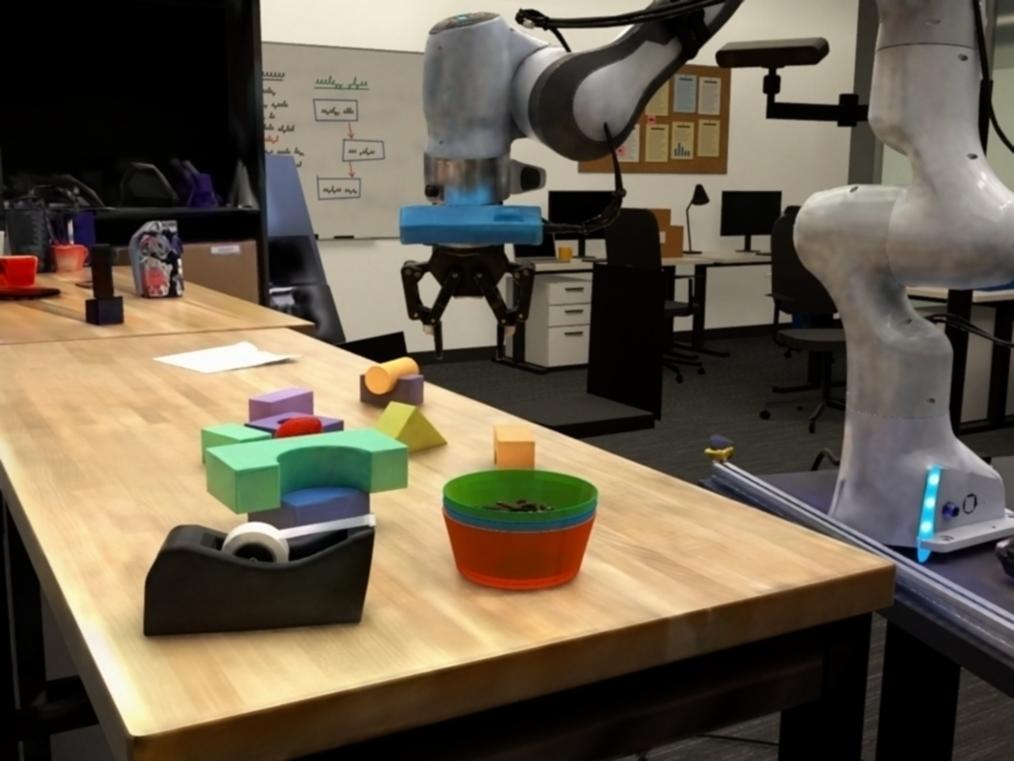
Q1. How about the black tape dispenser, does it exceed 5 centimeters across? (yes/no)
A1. Yes

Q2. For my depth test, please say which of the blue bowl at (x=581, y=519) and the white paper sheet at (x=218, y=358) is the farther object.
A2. white paper sheet

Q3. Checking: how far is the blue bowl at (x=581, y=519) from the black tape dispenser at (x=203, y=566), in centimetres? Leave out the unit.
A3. 27

